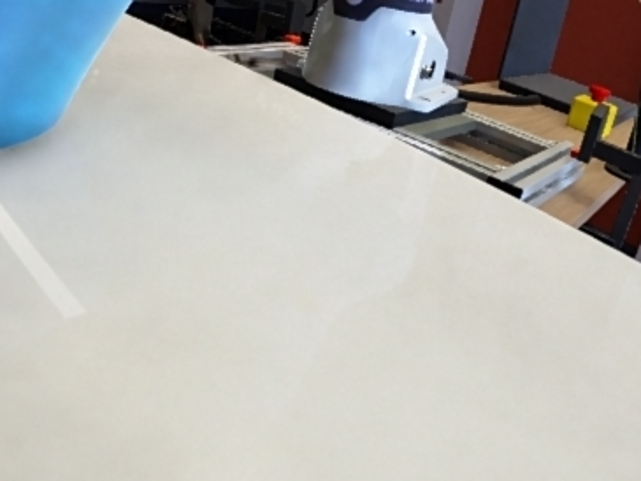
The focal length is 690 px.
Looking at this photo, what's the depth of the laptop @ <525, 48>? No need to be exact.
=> 137 cm
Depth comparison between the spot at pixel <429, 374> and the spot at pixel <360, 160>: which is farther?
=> The spot at pixel <360, 160>
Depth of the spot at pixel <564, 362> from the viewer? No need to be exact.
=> 18 cm
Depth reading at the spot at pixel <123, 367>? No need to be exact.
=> 14 cm
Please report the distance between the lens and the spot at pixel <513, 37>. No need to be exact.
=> 128 cm
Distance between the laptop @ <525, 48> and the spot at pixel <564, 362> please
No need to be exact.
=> 131 cm
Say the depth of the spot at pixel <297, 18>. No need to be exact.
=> 107 cm
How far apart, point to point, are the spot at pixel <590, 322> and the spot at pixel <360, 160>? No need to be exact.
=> 13 cm
